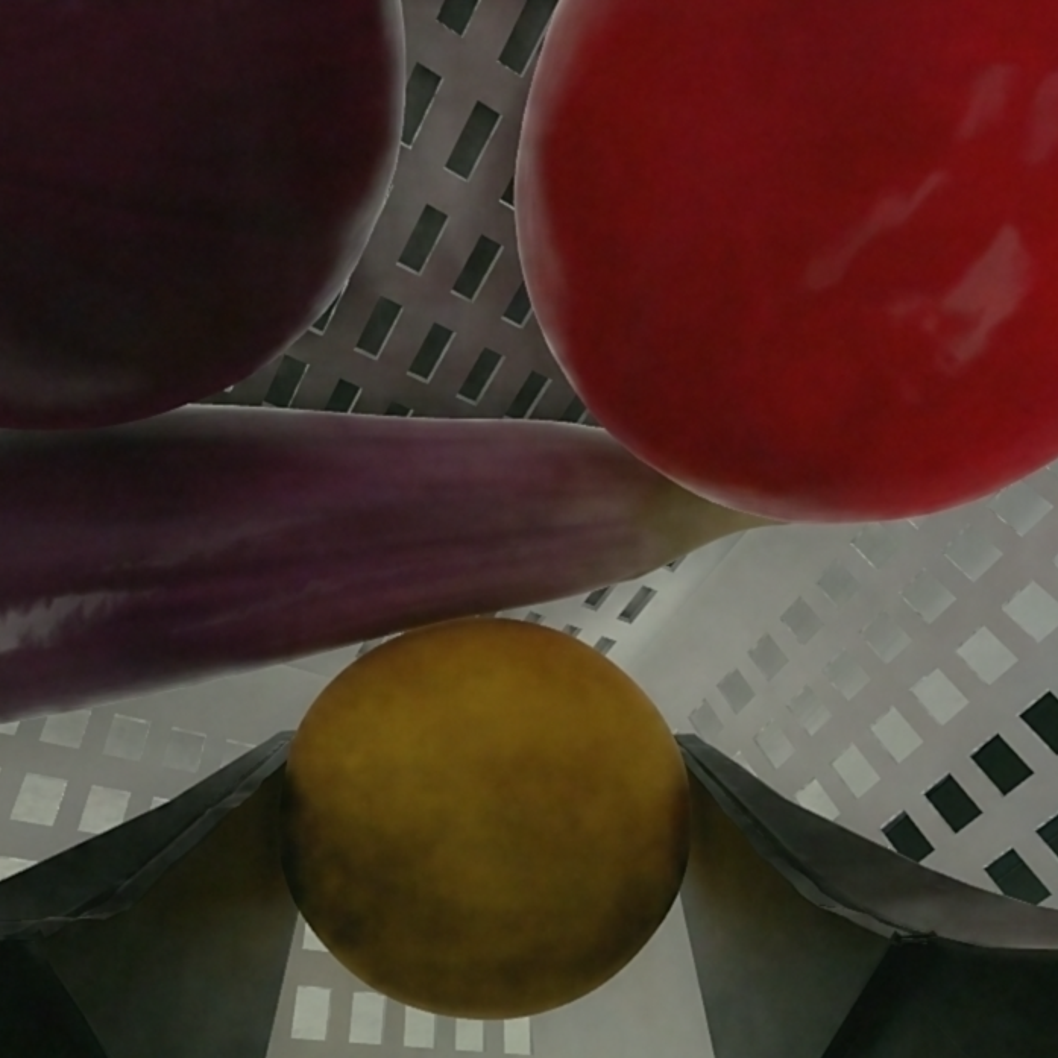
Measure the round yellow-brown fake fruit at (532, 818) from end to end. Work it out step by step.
Real size ≈ 5.6 cm
Edges: (279, 818), (691, 818)
Apparent size = 691 − 279 = 412 px
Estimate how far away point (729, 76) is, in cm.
6.5
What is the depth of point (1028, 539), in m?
0.134
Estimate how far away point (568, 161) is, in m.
0.078
